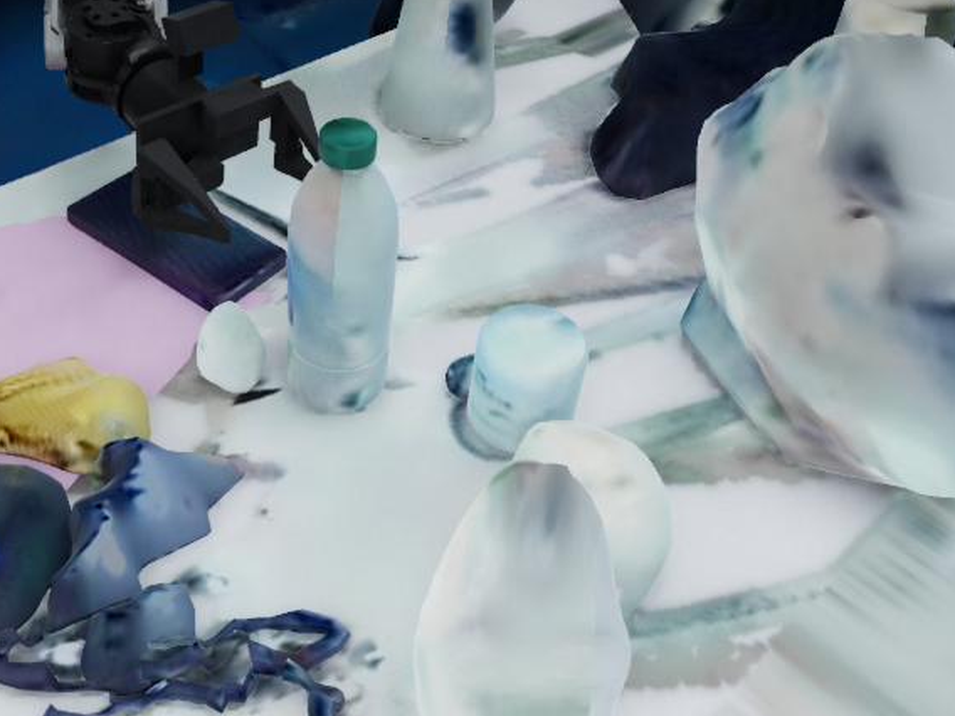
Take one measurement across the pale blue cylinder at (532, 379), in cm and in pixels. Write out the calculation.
True size ≈ 6.9 cm
Edges: (472, 370), (581, 387)
Apparent size = √((581 - 472)² + (387 - 370)²) = 110 px
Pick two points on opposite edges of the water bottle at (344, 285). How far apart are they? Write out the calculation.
True size ≈ 6.7 cm
Edges: (287, 284), (394, 287)
Apparent size = √((394 - 287)² + (287 - 284)²) = 107 px
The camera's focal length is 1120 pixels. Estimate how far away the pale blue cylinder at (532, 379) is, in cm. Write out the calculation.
Depth = focal length · true size / apparent size = 1120 · 6.9 / 110 = 70.3 cm
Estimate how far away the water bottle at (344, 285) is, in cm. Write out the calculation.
Depth = focal length · true size / apparent size = 1120 · 6.7 / 107 = 70.1 cm
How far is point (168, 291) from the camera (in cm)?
83.1
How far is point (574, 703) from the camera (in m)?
0.53
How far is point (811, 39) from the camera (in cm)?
100.9
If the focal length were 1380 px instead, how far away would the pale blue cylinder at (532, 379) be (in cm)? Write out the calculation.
Depth = focal length · true size / apparent size = 1380 · 6.9 / 110 = 86.6 cm
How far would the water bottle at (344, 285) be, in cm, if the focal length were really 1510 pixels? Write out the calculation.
Depth = focal length · true size / apparent size = 1510 · 6.7 / 107 = 94.6 cm
